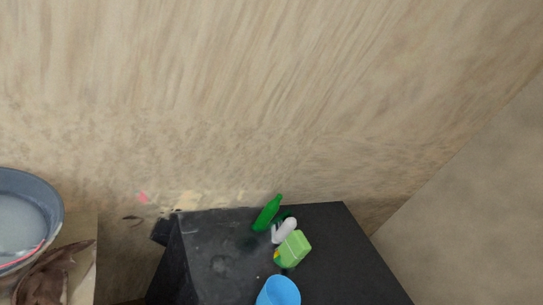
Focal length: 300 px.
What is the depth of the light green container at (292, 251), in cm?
109.6
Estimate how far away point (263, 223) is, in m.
1.206
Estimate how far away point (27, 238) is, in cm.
67.6
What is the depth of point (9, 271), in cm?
55.7
